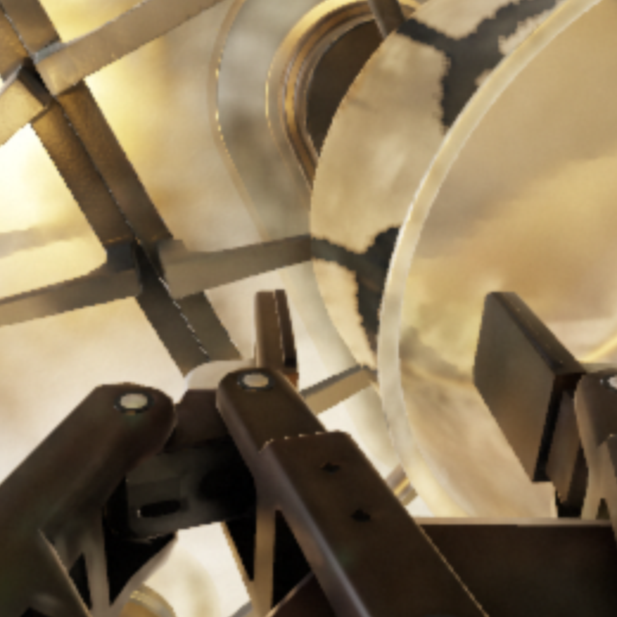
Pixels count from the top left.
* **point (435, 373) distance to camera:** 305 millimetres
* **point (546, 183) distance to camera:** 286 millimetres
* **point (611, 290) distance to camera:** 311 millimetres
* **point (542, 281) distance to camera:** 301 millimetres
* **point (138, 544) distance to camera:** 118 millimetres
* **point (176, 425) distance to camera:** 118 millimetres
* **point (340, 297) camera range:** 233 millimetres
